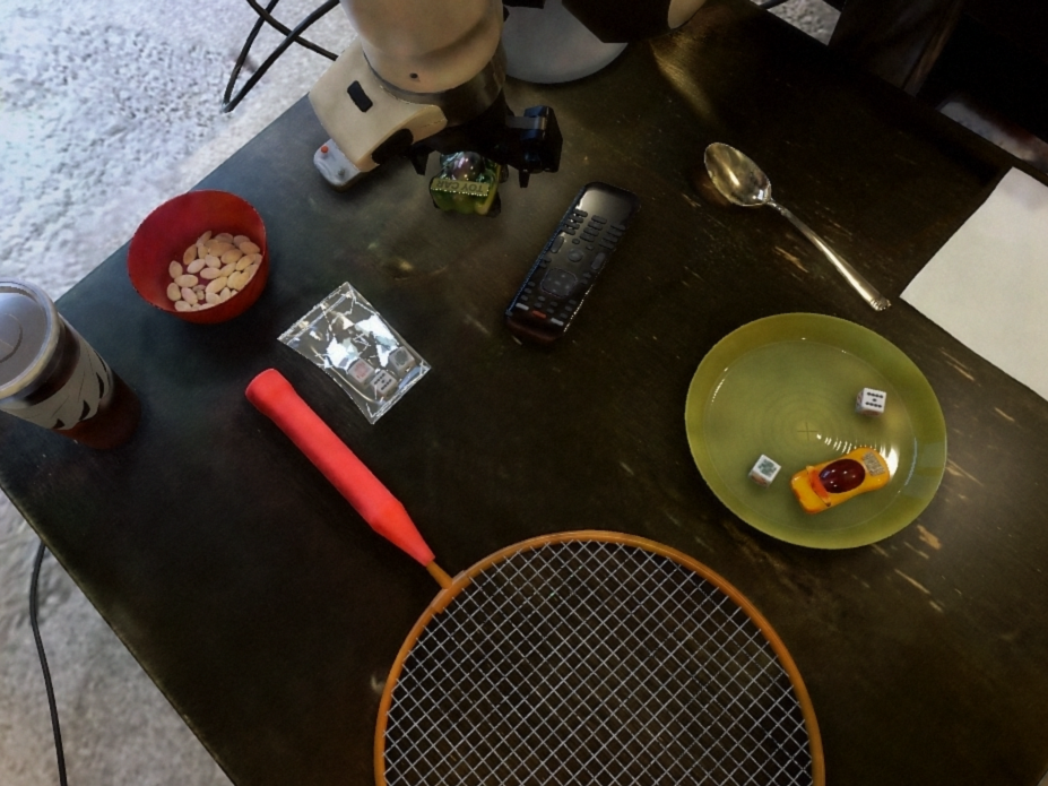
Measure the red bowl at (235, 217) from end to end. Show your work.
Actual span ≈ 12.1 cm
Opposite edges: (127, 256), (269, 256)
Span in the image = 269 - 127 = 142 px
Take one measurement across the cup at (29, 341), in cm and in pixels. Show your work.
Actual span ≈ 8.5 cm
Opposite edges: (3, 411), (47, 294)
Span in the image = √((47 - 3)² + (411 - 294)²) = 125 px
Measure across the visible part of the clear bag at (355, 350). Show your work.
Actual span ≈ 6.6 cm
Opposite edges: (330, 376), (386, 321)
Span in the image = √((386 - 330)² + (376 - 321)²) = 78 px
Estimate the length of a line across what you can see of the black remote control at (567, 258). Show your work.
Actual span ≈ 5.3 cm
Opposite edges: (546, 245), (598, 278)
Span in the image = √((598 - 546)² + (278 - 245)²) = 62 px
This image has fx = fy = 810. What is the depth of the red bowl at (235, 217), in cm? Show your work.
Depth = focal length · actual span / span in the image = 810 · 12.1 / 142 = 69.0 cm
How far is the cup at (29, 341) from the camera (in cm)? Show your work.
Depth = focal length · actual span / span in the image = 810 · 8.5 / 125 = 55.1 cm
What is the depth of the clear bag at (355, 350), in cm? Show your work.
Depth = focal length · actual span / span in the image = 810 · 6.6 / 78 = 68.5 cm
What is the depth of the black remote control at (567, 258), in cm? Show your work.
Depth = focal length · actual span / span in the image = 810 · 5.3 / 62 = 69.2 cm
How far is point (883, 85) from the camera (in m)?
0.726
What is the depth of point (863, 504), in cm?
59.2
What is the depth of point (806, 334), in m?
0.638
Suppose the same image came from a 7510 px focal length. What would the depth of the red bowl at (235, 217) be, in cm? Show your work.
Depth = focal length · actual span / span in the image = 7510 · 12.1 / 142 = 639.9 cm
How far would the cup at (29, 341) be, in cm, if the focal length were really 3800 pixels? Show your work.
Depth = focal length · actual span / span in the image = 3800 · 8.5 / 125 = 258.4 cm
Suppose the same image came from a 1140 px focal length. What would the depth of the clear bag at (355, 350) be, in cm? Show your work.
Depth = focal length · actual span / span in the image = 1140 · 6.6 / 78 = 96.5 cm
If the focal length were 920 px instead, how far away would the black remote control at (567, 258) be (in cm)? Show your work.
Depth = focal length · actual span / span in the image = 920 · 5.3 / 62 = 78.6 cm
